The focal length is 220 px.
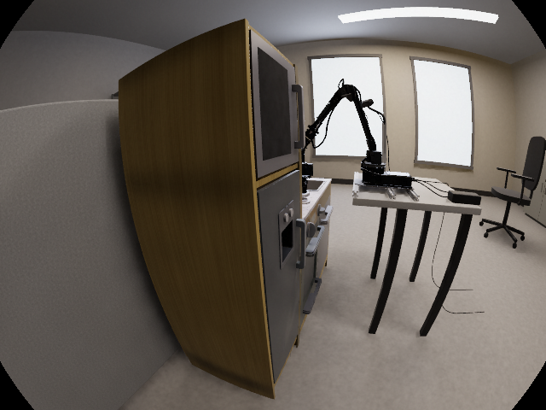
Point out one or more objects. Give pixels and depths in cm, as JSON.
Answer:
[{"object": "oven door", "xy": [310, 276], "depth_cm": 95.3}, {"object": "freezer door", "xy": [276, 151], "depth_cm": 41.8}, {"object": "gray fridge door", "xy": [282, 267], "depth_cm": 50.8}]

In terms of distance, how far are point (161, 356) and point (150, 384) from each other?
14.9 centimetres

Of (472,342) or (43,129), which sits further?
(472,342)

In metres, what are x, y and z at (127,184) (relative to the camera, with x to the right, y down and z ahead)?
(-0.380, -0.052, 0.477)

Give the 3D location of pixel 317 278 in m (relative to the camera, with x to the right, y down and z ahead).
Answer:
(0.219, 0.360, 1.001)

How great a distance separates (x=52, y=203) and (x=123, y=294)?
1.173 ft

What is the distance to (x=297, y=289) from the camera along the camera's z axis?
0.674 metres

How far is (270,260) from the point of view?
0.426 metres

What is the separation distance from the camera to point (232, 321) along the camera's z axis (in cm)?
46.9

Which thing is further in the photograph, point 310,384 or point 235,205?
point 310,384

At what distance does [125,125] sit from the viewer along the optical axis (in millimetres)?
421

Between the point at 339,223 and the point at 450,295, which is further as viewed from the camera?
the point at 339,223

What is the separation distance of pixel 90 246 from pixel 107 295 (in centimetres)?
16.1

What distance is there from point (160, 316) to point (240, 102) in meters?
0.794

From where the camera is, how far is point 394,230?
68.0 cm

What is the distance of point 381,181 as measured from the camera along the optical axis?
2.350ft

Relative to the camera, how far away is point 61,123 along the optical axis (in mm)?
327

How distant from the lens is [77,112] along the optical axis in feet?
1.185
